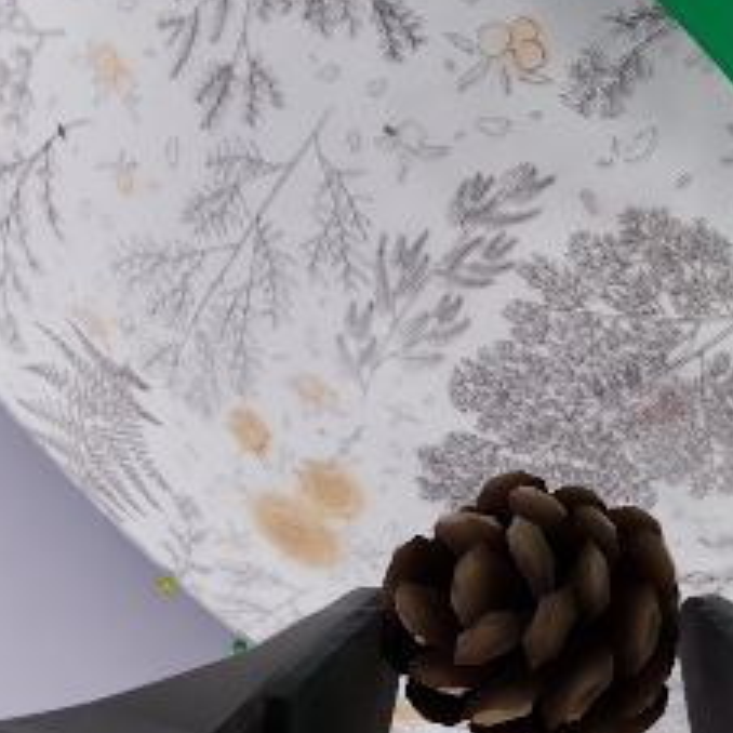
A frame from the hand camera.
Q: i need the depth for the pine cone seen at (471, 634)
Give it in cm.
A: Around 8.4 centimetres
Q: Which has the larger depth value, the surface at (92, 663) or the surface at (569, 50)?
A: The surface at (92, 663)
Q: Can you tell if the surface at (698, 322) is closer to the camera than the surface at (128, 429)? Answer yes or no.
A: Yes
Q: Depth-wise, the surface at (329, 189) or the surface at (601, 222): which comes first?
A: The surface at (601, 222)
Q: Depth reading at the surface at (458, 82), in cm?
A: Around 19.1 centimetres
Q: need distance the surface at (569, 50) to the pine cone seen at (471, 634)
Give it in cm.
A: Around 14.3 centimetres
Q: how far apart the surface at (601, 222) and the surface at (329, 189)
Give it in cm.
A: Around 8.1 centimetres
